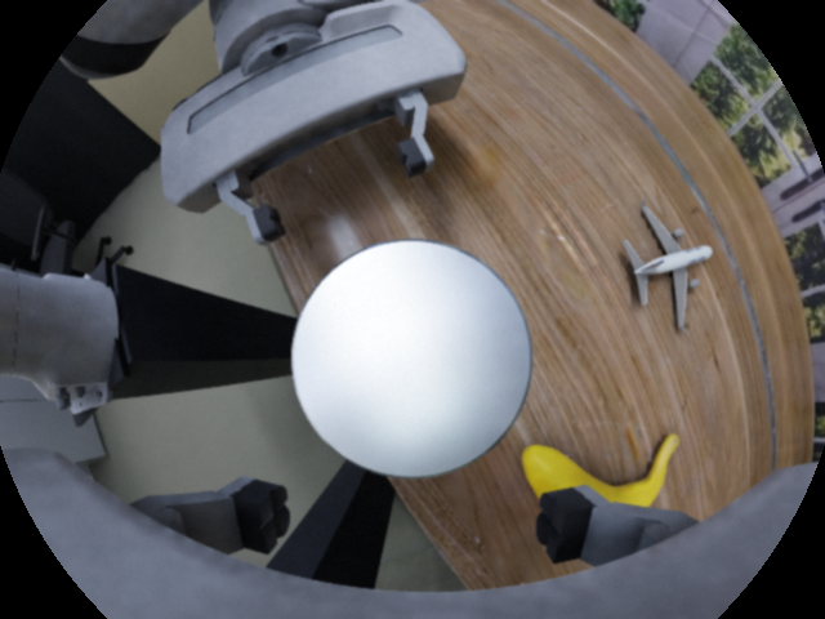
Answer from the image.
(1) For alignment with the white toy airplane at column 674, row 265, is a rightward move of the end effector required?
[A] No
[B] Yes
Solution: [B] Yes
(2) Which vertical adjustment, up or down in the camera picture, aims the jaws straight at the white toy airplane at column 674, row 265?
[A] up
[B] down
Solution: [A] up
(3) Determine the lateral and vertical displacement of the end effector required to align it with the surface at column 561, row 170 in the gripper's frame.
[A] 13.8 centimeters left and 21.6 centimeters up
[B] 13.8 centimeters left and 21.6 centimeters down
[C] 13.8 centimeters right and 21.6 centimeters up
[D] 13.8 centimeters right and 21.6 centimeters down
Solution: [C] 13.8 centimeters right and 21.6 centimeters up
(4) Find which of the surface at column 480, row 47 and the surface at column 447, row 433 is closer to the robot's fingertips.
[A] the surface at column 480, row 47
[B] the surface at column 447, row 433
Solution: [B] the surface at column 447, row 433
